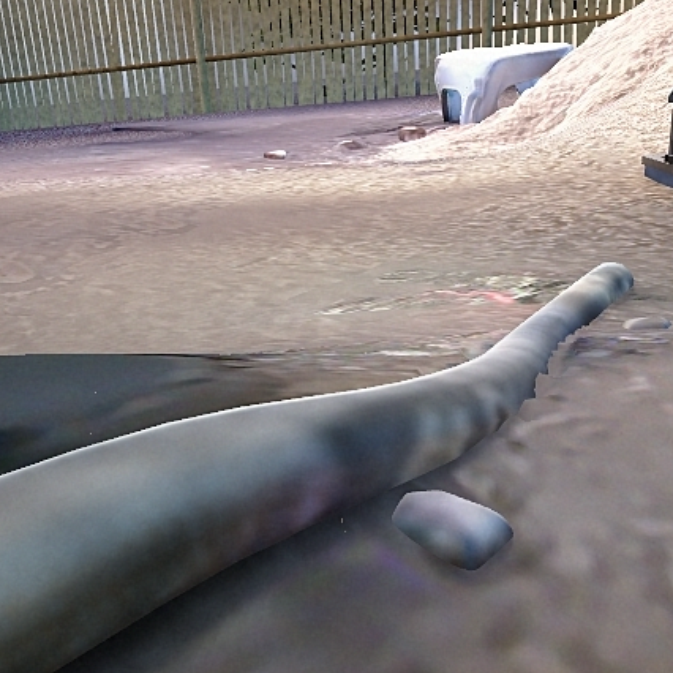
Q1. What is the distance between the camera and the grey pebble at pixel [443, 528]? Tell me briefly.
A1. Around 0.178 m.

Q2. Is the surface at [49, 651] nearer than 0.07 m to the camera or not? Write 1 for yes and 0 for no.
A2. 0

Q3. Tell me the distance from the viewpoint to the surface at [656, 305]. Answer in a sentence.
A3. It's roughly 0.508 m from the lens.

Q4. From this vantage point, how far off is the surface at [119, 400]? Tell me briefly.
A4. About 0.214 m from the camera.

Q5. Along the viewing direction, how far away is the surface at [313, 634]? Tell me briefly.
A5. Estimated at 0.139 m.

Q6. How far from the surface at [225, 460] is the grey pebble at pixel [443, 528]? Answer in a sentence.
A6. I get 0.056 m.

